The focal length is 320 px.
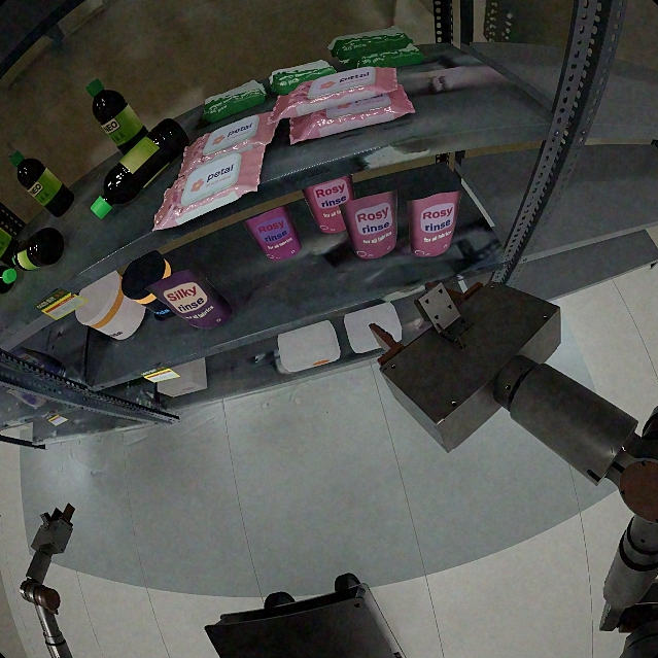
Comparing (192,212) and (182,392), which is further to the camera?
(182,392)

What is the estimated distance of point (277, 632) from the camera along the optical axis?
52.5cm

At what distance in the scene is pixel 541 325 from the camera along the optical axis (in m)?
0.21

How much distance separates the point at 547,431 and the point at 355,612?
695mm

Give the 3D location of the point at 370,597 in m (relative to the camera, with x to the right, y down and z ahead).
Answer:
(0.105, 0.685, 0.602)

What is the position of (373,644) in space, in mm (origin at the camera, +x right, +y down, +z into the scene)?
(104, 740, 479)

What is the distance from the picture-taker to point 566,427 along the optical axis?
0.15m

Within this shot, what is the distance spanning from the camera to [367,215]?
0.61m

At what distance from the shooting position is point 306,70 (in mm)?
420

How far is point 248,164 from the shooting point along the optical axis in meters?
0.35

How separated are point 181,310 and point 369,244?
0.44 metres

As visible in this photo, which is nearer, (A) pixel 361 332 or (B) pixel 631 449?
(B) pixel 631 449

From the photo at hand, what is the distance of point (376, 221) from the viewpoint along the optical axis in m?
0.62

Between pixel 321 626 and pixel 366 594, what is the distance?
14.5cm

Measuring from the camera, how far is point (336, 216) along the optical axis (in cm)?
72.2

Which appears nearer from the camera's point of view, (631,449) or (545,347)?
(631,449)

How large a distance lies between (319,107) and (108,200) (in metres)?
0.34
